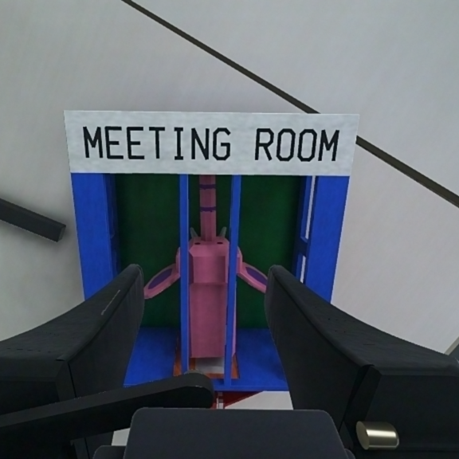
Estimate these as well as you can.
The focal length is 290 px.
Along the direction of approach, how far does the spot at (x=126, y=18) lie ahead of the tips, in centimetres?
12 cm
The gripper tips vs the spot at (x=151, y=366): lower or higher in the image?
higher
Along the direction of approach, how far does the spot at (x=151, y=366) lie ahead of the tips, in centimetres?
3 cm
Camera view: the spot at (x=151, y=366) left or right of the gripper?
left
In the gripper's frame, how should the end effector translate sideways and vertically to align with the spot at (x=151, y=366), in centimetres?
left: 3 cm and down: 9 cm
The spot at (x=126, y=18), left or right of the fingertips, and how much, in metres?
left: 0.05 m
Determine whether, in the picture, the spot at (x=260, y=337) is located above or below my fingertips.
below
